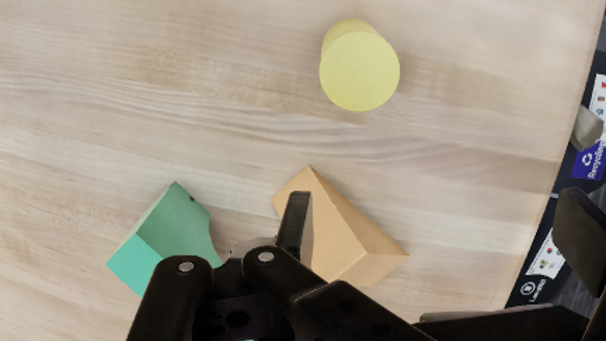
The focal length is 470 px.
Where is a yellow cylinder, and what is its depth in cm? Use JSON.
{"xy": [358, 79], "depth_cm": 21.7}
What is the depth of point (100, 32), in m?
0.280
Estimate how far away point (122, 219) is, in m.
0.315
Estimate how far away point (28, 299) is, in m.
0.336
